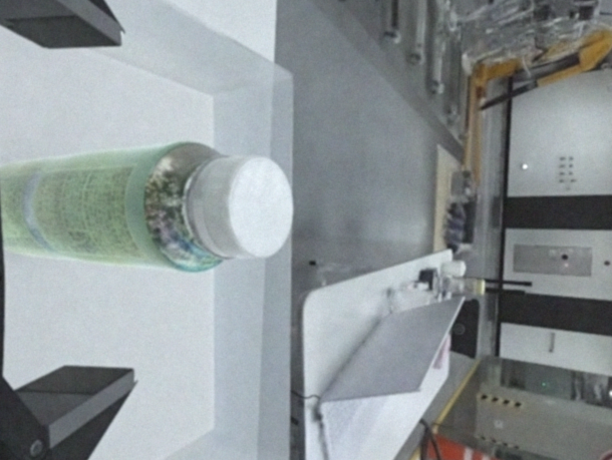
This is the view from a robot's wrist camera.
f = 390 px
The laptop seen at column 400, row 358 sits 74cm from the camera.
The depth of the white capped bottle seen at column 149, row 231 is 15cm.
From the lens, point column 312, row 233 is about 200cm away.
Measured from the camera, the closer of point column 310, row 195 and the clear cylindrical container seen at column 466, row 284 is the clear cylindrical container seen at column 466, row 284.
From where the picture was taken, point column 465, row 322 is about 159cm away.
